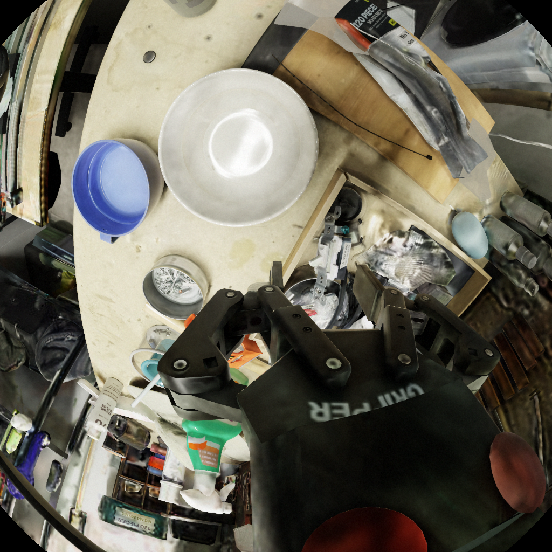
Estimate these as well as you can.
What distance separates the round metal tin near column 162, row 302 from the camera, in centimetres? 32.8
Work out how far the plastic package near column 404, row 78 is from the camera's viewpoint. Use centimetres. 15.2
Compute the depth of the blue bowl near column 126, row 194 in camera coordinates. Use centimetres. 25.0
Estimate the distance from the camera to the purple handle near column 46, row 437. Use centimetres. 41.3
